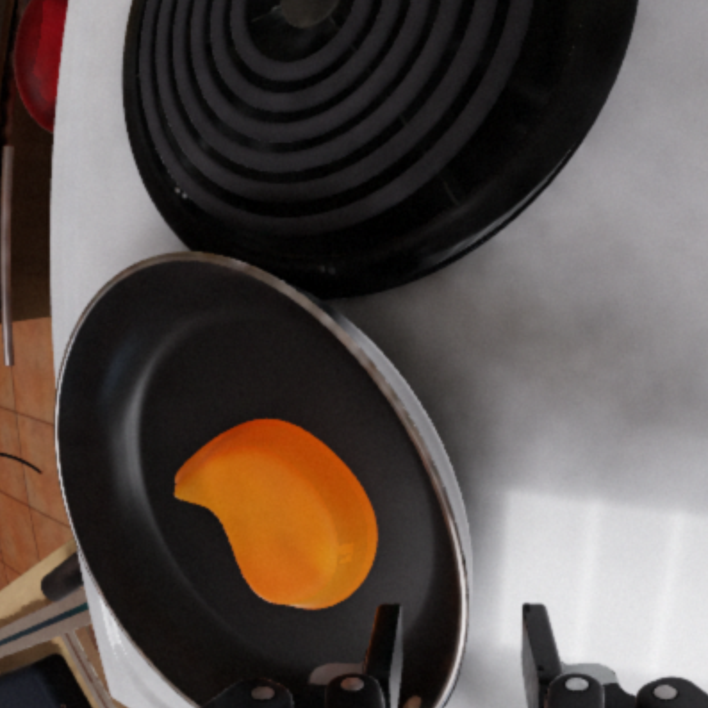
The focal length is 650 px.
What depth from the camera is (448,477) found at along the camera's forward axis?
0.18 metres

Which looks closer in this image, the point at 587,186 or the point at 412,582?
the point at 587,186

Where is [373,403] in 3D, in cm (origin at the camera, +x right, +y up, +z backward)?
(0.7, -1.7, -22.3)

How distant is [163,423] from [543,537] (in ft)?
0.56

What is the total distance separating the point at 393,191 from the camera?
8.54 inches

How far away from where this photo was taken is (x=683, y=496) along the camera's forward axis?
186 mm

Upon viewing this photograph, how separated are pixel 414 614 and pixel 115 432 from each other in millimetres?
162

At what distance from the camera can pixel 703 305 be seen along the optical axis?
176 millimetres

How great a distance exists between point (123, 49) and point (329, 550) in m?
0.26

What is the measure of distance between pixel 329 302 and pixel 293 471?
6.5cm

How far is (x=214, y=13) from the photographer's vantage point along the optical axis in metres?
0.25

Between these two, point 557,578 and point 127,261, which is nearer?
point 557,578

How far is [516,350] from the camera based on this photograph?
21.1cm

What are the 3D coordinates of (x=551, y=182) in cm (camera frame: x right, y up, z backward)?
(6.2, 5.5, -19.7)

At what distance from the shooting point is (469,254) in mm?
215

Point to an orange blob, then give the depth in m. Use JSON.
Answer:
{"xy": [321, 551], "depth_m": 0.233}

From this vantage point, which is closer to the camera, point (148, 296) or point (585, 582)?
point (585, 582)

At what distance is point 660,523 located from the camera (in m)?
0.19
